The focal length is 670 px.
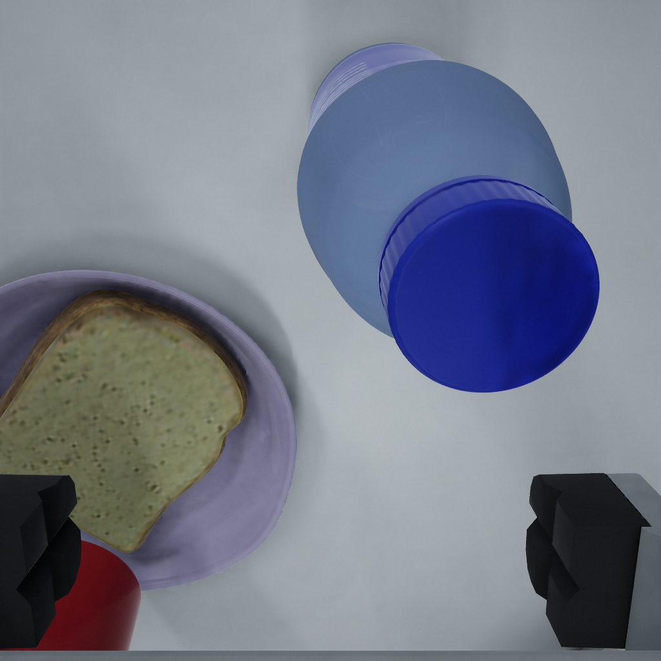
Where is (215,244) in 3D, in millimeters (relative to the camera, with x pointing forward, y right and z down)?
(338, -58, -43)

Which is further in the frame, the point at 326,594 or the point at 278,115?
the point at 326,594

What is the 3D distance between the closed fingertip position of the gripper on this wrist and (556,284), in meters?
0.062

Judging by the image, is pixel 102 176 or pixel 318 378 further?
pixel 318 378

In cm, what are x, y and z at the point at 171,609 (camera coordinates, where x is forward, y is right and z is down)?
(44.4, -10.5, 18.4)

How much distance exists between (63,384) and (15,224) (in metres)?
0.082

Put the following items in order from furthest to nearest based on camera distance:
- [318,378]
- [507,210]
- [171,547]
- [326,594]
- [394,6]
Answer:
[326,594] → [171,547] → [318,378] → [394,6] → [507,210]

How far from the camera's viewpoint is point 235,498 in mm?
391

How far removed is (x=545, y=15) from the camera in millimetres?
297

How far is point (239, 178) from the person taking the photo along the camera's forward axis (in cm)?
32.4

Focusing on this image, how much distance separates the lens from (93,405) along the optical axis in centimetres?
33.9

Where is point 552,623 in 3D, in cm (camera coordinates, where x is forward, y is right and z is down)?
(9.0, 3.0, 4.0)

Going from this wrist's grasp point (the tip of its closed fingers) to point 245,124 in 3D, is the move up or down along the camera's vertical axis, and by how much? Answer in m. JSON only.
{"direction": "up", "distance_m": 0.124}

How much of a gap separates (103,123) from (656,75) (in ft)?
0.840

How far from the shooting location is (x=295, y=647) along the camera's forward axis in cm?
46.2

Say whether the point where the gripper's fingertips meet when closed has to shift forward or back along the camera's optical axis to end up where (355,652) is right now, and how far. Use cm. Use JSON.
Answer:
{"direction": "back", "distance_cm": 5.3}

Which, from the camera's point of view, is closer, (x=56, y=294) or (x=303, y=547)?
(x=56, y=294)

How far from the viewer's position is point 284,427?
352mm

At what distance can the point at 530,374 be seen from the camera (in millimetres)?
131

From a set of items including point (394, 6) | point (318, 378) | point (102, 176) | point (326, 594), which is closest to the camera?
point (394, 6)

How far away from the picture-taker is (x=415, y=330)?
126 millimetres

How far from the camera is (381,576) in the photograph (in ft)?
1.432

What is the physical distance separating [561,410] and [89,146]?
28.8cm

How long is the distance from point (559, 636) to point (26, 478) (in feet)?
0.248

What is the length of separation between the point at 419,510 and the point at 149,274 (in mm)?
215

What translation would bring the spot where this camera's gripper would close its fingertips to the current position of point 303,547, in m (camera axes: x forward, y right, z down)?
(0.321, -0.013, 0.109)

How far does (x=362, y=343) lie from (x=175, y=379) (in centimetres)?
10.0
